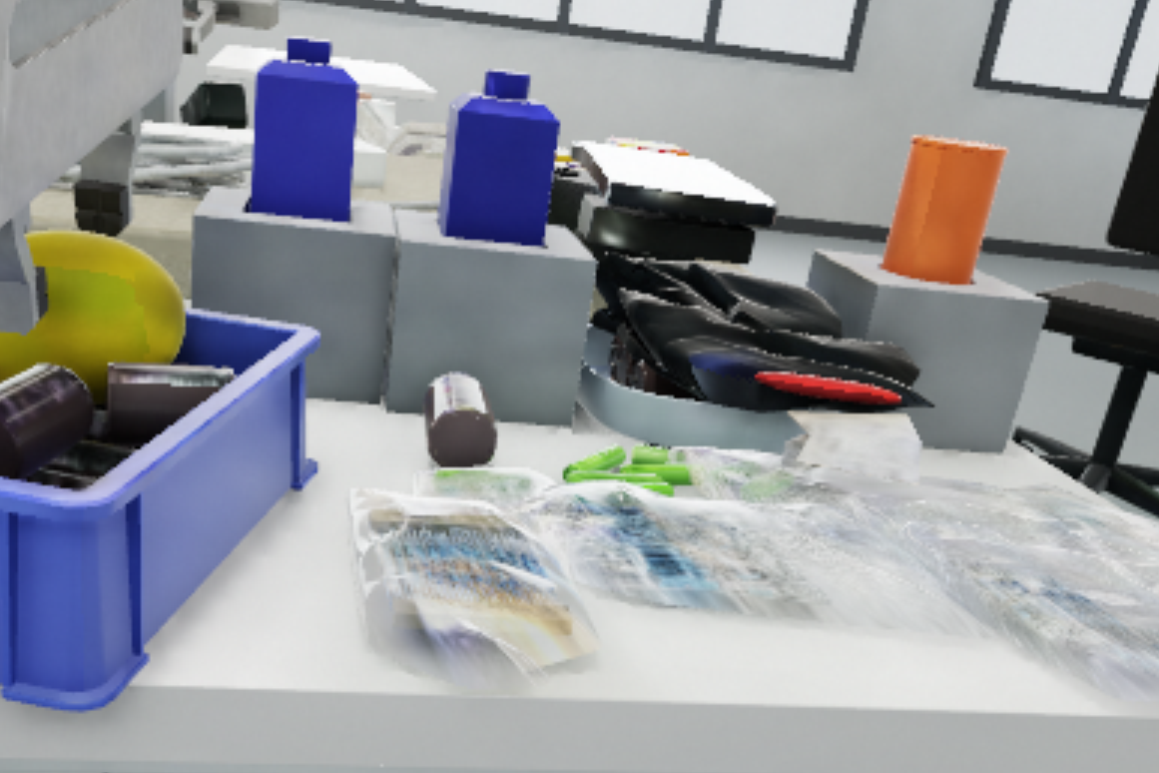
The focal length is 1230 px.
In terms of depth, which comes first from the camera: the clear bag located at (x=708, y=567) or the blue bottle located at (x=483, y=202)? the clear bag
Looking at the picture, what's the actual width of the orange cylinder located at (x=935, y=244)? about 0.044 m
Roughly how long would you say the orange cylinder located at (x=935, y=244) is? about 0.067 m
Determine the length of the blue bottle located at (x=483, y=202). about 0.074 m
